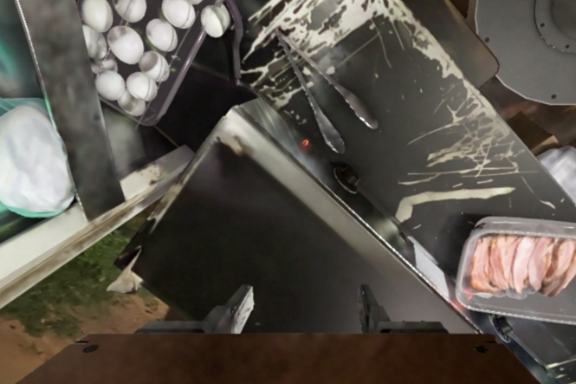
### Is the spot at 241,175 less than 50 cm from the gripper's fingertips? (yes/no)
Yes.

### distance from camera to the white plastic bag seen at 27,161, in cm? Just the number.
32.9

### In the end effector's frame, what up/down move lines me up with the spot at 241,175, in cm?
up 6.2

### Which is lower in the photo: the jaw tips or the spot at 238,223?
The jaw tips.

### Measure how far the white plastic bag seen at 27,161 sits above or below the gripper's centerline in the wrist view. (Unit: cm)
up 8.4

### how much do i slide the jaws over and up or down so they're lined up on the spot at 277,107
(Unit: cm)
left 7.4; up 17.4

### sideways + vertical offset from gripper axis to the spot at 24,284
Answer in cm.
left 36.8; down 7.0

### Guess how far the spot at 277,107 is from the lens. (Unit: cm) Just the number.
55.2

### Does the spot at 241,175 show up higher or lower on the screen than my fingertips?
Higher.

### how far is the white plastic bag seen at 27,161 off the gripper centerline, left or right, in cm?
left 29.7

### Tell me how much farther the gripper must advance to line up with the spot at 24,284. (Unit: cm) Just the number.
19.1

